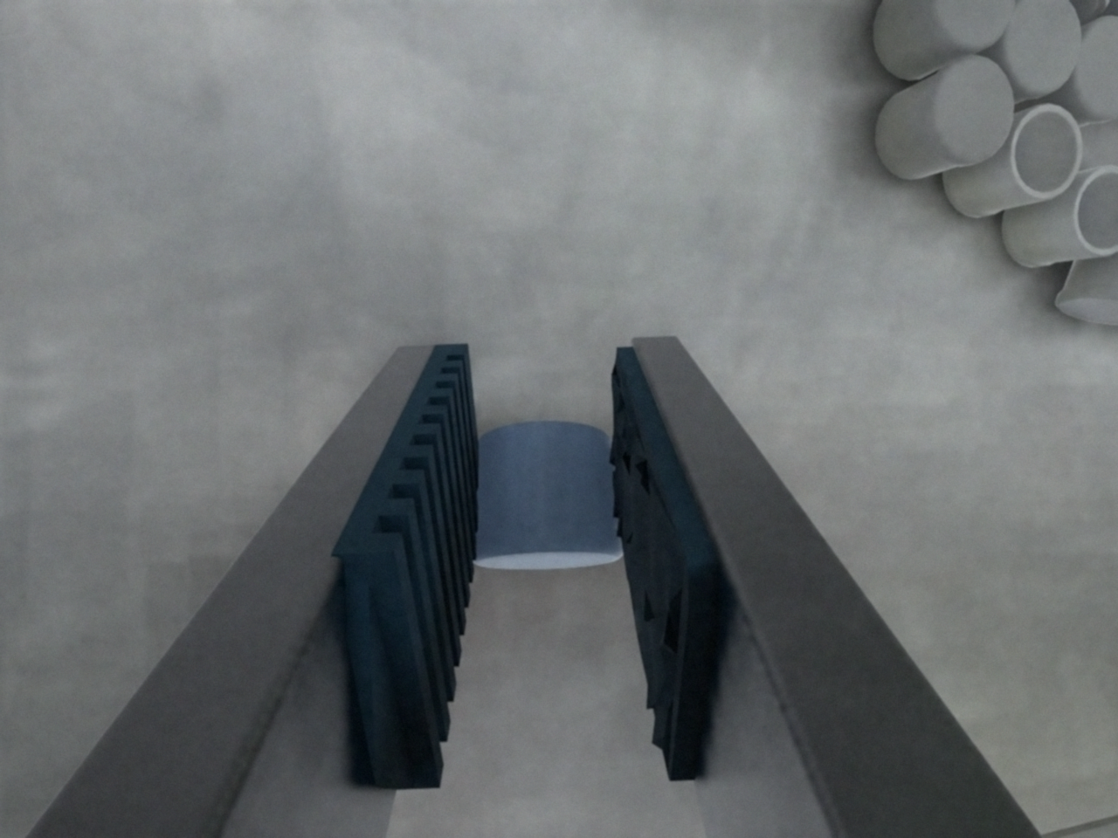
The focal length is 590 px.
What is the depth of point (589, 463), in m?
0.07
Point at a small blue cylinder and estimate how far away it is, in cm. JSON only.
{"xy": [569, 488], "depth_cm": 7.3}
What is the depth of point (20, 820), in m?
0.11
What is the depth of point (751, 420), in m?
0.14
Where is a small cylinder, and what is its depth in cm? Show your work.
Position in the image: (940, 125)
Opposite edges: (924, 79), (967, 165)
Apparent span = sqrt((967 - 924)^2 + (165 - 79)^2) = 96 px
Actual span: about 2.0 cm
Distance from the camera = focal length * actual span / apparent span = 590 * 2.0 / 96 = 12.3 cm
